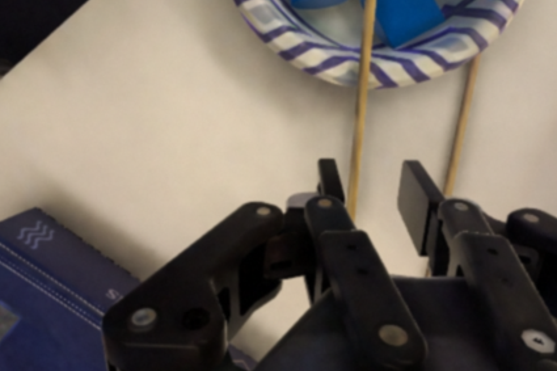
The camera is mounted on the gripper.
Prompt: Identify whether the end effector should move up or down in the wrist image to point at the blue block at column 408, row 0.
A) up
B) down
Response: A

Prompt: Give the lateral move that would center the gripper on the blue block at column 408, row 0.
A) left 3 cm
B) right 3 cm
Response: B

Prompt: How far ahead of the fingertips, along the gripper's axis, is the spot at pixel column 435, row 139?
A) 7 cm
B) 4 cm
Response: A

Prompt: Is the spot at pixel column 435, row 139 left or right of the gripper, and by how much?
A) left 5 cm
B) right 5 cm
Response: B

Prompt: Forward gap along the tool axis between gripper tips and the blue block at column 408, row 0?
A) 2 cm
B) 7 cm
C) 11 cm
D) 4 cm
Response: B

